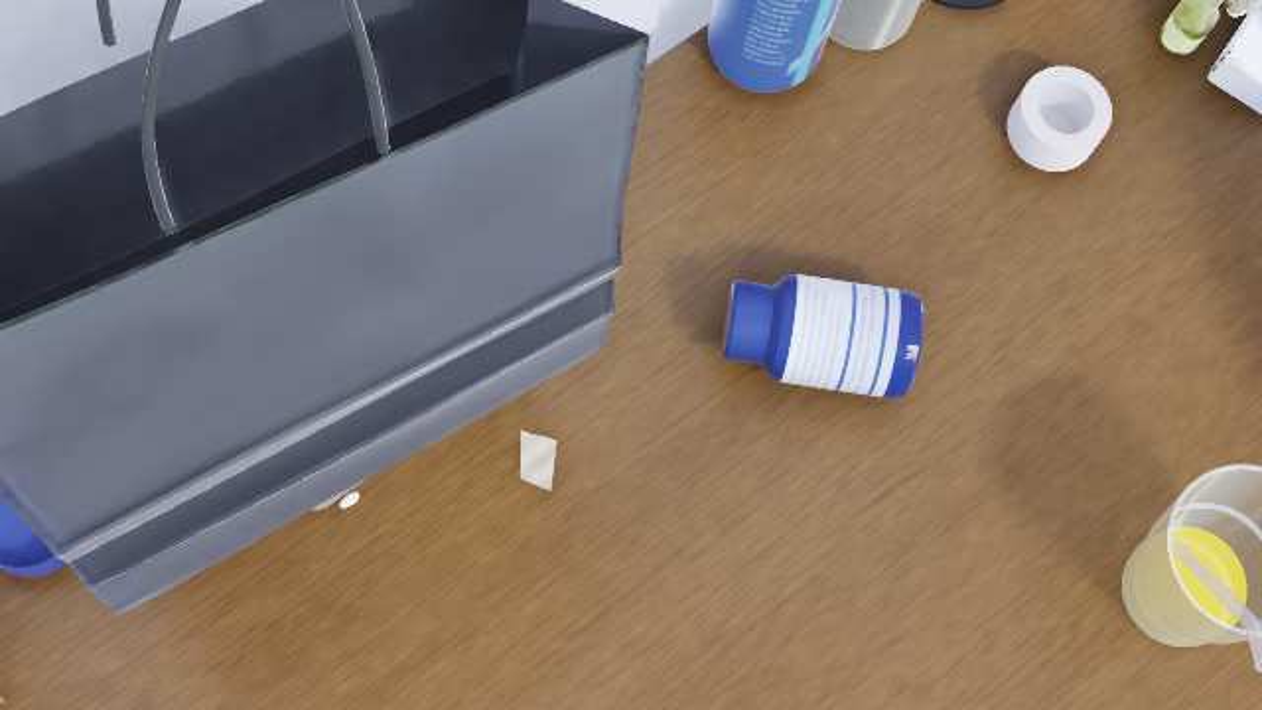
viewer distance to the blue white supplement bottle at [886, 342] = 98.6cm
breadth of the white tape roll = 5.0cm
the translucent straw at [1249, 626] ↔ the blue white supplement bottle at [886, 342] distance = 22.6cm
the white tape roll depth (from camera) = 106.2cm
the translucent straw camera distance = 89.7cm
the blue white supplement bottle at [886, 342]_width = 7.7cm
